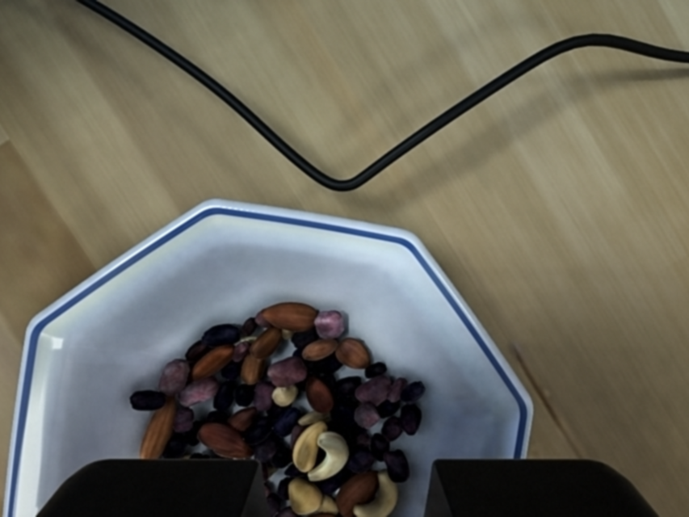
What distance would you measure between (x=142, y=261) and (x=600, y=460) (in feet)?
0.688

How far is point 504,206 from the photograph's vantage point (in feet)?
0.596

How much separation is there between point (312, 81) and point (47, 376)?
148mm

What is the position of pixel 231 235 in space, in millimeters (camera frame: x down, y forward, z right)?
(-8, 135, -37)

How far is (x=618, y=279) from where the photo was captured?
18.4cm

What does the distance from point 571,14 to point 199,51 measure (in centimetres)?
16.2

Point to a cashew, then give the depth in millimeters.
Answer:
[307, 445], 159 millimeters

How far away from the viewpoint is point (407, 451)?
167 mm

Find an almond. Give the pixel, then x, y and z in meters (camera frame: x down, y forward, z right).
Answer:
(317, 400), at (0.057, 0.167, -0.011)

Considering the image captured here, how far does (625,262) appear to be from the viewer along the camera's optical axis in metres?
0.184

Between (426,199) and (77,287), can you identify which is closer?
(77,287)

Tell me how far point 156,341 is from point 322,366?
0.215 ft

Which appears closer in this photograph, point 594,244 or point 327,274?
point 327,274

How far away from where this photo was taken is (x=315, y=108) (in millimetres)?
178

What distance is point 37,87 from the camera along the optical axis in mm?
175

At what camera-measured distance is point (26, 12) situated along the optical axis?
17.4cm

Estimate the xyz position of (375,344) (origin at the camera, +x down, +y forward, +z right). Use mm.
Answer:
(35, 168, 12)

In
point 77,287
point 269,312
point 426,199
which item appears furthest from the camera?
point 426,199

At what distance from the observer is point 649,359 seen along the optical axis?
186mm
